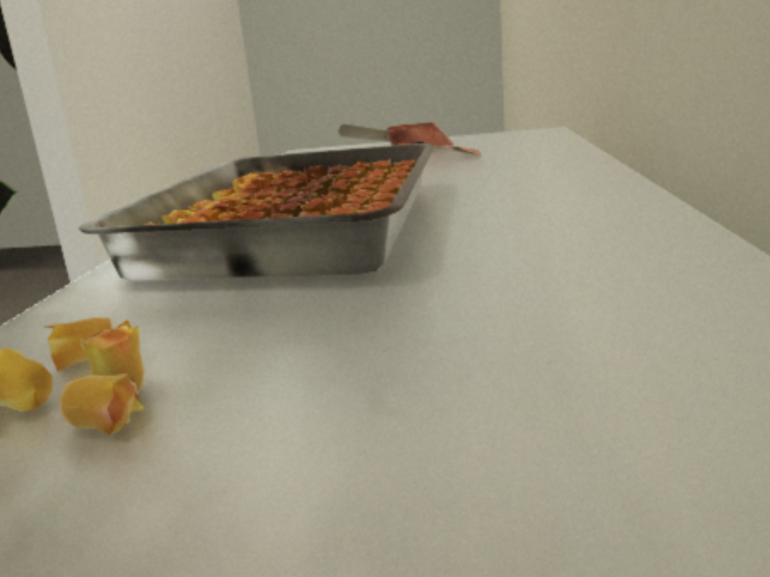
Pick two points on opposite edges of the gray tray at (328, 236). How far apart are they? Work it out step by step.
True size ≈ 27.5 cm
Edge pixels: (83, 232), (411, 207)
Apparent size = √((411 - 83)² + (232 - 207)²) = 329 px
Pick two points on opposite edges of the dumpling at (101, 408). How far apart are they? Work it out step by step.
True size ≈ 2.9 cm
Edge pixels: (100, 375), (102, 431)
Apparent size = √((102 - 100)² + (431 - 375)²) = 56 px
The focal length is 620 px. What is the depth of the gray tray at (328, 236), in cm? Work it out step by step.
Depth = focal length × true size / apparent size = 620 × 27.5 / 329 = 51.8 cm
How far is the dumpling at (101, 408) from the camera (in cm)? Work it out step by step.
Depth = focal length × true size / apparent size = 620 × 2.9 / 56 = 32.1 cm
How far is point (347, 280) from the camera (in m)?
0.507
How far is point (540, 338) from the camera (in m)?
0.372
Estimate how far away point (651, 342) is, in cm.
35.3
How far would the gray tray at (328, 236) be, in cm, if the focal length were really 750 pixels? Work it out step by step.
Depth = focal length × true size / apparent size = 750 × 27.5 / 329 = 62.7 cm
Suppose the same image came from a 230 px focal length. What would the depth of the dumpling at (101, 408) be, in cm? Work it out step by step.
Depth = focal length × true size / apparent size = 230 × 2.9 / 56 = 11.9 cm
